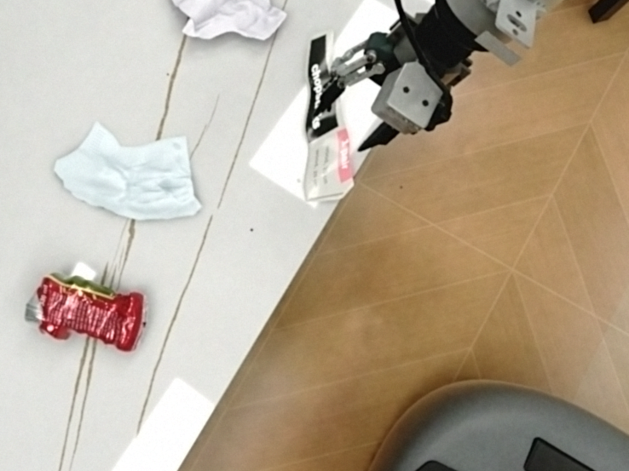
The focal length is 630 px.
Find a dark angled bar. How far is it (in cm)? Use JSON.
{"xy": [614, 0], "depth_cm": 140.6}
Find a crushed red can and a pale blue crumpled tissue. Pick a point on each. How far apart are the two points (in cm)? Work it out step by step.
Crushed red can: pixel (85, 304), depth ≈ 66.6 cm
Pale blue crumpled tissue: pixel (154, 174), depth ≈ 71.7 cm
Gap across the image ≈ 15.1 cm
Depth gap = 71.7 − 66.6 = 5.1 cm
Distance = √(gap across the image² + depth gap²) = √(15.1² + 5.1²) = 15.9 cm
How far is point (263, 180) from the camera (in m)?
0.725
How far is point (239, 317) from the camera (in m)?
0.696
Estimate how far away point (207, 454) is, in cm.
138.0
